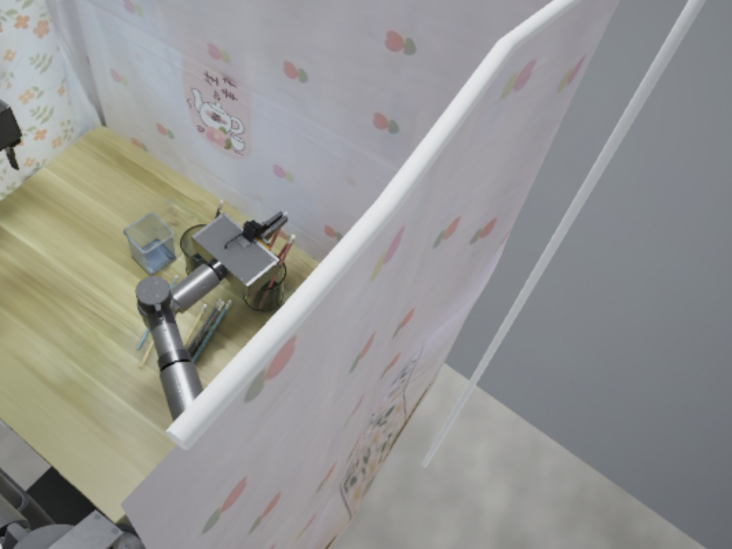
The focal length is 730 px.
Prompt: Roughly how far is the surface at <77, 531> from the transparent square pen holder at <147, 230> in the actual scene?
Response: 0.919 m

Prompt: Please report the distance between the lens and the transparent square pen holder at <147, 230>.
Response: 1.555 m

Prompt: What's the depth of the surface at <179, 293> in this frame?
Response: 1.282 m

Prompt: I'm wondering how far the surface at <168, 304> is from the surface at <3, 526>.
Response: 0.527 m

